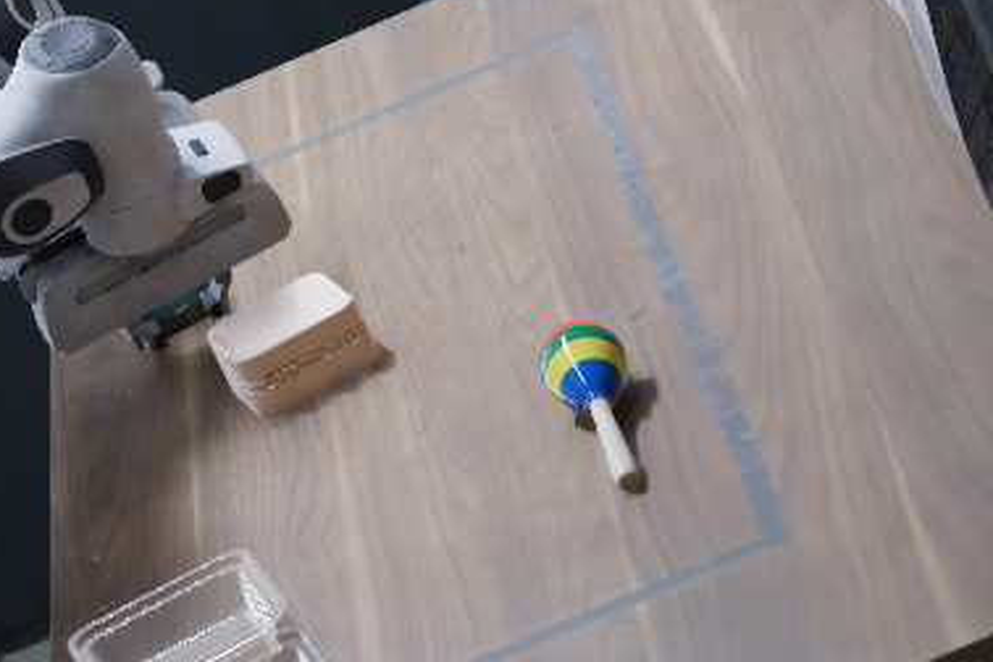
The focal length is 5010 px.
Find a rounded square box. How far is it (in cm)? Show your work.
Location: (300, 337)
Opposite edges: (228, 380), (358, 310)
Span in pixels = √((358 − 228)² + (380 − 310)²) = 148 px
Actual span ≈ 10.9 cm
Depth = focal length × actual span / span in pixels = 5010 × 10.9 / 148 = 369.0 cm
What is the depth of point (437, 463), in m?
3.347
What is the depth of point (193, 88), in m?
5.405
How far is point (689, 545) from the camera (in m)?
3.070
